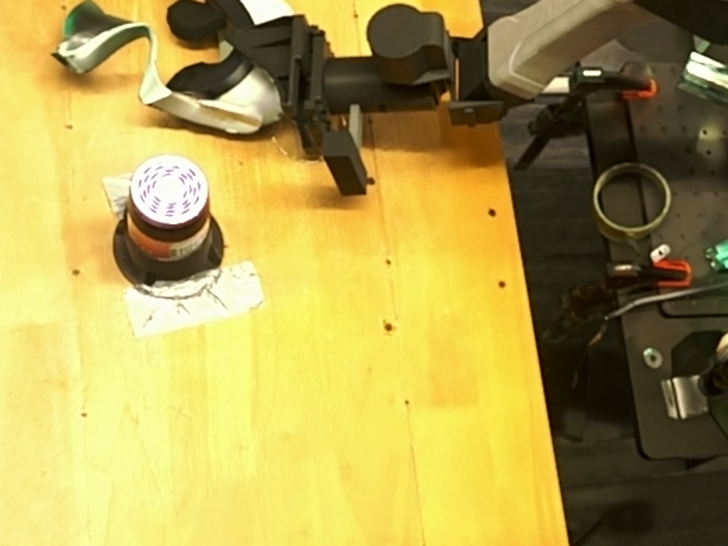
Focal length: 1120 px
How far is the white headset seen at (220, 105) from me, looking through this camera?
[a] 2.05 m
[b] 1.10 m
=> [b] 1.10 m
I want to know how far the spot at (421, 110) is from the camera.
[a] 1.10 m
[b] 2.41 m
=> [a] 1.10 m
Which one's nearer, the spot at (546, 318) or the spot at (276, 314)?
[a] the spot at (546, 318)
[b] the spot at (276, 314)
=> [b] the spot at (276, 314)
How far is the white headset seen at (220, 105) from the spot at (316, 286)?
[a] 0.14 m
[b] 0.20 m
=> [b] 0.20 m
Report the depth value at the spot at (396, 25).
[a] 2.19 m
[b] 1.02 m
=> [b] 1.02 m
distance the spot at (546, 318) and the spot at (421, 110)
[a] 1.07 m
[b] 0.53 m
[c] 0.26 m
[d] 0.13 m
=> [a] 1.07 m
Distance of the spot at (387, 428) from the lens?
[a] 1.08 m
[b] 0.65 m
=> [a] 1.08 m
